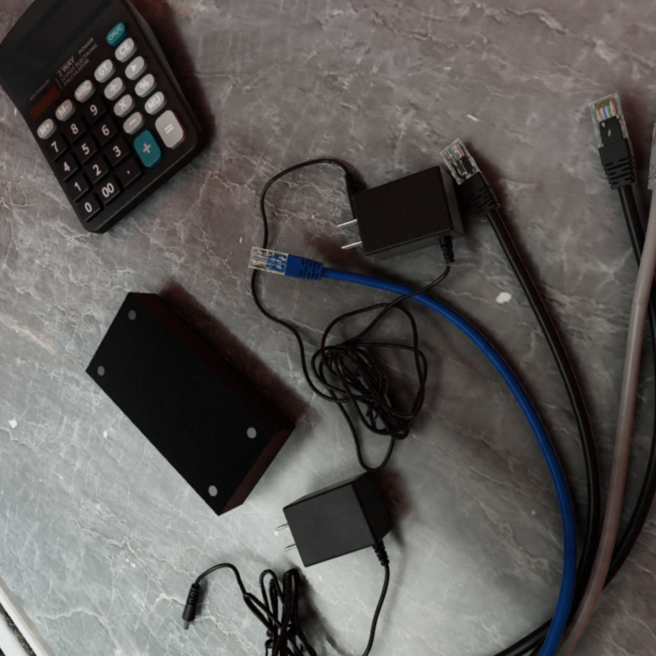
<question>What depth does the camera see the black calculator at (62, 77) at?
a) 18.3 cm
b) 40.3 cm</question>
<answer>b</answer>
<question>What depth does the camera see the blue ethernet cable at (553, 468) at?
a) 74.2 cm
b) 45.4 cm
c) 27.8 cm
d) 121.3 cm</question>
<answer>c</answer>
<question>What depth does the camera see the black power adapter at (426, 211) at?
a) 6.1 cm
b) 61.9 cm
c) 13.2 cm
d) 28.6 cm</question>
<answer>d</answer>
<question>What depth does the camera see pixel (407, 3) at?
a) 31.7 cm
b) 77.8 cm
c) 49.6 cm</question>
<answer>a</answer>
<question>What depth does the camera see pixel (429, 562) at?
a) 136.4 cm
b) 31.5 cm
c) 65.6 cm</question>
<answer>b</answer>
